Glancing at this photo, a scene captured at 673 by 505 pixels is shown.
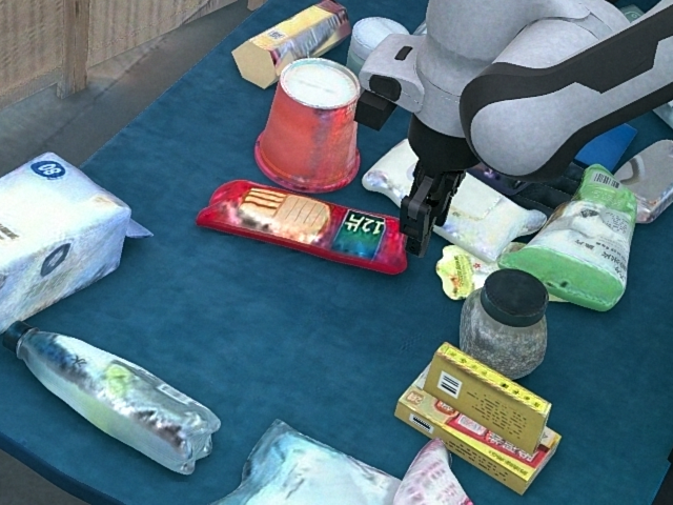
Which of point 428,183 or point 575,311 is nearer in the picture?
point 428,183

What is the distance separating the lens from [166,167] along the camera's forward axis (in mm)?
1641

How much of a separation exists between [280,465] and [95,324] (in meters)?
0.255

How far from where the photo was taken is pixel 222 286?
152.3 centimetres

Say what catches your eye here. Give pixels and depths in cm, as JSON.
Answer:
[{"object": "red cracker package", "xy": [241, 214], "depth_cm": 156.0}, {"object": "clear bottle", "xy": [76, 374], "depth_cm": 134.0}, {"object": "yellow narrow box", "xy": [453, 376], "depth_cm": 139.4}, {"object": "red tapered container", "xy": [302, 134], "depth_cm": 160.5}]

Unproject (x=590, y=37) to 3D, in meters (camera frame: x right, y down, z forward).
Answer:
(0.199, -0.169, 1.151)

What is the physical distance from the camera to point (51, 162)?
4.846 ft

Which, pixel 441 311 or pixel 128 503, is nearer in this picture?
pixel 128 503

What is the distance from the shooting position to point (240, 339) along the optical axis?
1474 mm

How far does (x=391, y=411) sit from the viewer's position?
1.436 meters

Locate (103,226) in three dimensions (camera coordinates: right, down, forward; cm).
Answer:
(-22.7, -2.5, 142.9)

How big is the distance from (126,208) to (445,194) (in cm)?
32.4

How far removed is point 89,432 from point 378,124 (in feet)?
1.288

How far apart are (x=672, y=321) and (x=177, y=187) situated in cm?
56.0

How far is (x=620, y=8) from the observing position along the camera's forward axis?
75.66 inches

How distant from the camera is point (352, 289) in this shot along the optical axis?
1548 mm

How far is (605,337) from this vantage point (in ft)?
5.101

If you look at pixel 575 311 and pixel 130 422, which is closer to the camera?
pixel 130 422
